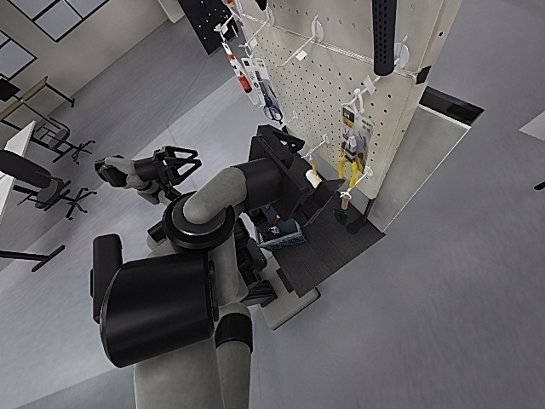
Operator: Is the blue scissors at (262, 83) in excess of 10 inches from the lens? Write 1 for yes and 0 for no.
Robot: 1
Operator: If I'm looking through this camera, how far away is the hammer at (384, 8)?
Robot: 6.2 inches
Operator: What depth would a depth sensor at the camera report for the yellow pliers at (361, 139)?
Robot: 12.2 inches
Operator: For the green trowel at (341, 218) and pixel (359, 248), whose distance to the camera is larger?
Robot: pixel (359, 248)
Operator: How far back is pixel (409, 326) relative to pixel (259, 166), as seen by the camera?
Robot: 41.4 inches
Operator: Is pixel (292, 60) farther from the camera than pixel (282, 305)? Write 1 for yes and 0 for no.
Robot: 0
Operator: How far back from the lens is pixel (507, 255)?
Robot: 48.6 inches
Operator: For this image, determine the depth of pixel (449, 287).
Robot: 49.7 inches
